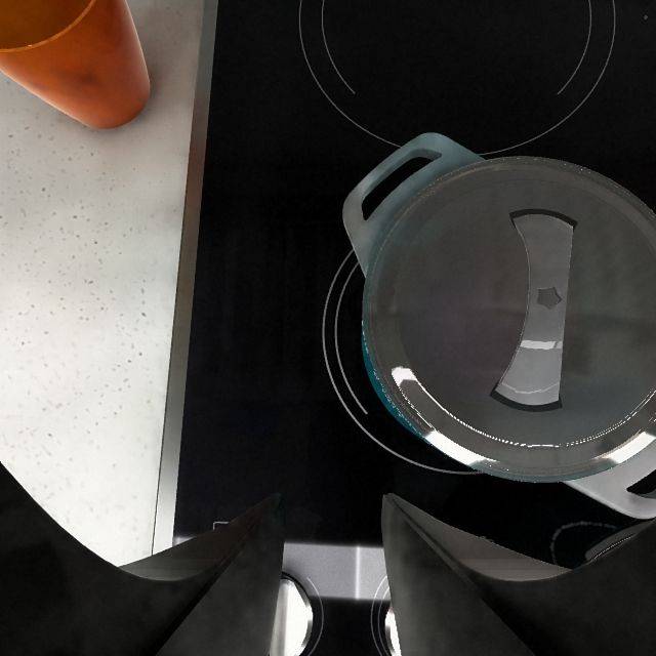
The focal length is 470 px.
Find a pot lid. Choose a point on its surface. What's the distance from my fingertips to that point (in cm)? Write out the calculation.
Where the fingertips would meet: at (333, 506), depth ≈ 12.6 cm
Pot lid: at (484, 287), depth ≈ 15.4 cm
Forward = object depth - fingertip depth = 15.4 - 12.6 = 2.8 cm
Right of the fingertips ≈ 5.0 cm
Down from the fingertips ≈ -6.1 cm
Straight-line distance = sqrt(forward^2 + right^2 + down^2) = sqrt(2.8^2 + 5.0^2 + (-6.1)^2) = 8.4 cm
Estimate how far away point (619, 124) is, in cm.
25.6
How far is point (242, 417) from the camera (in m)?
0.239
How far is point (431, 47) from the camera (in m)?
0.269
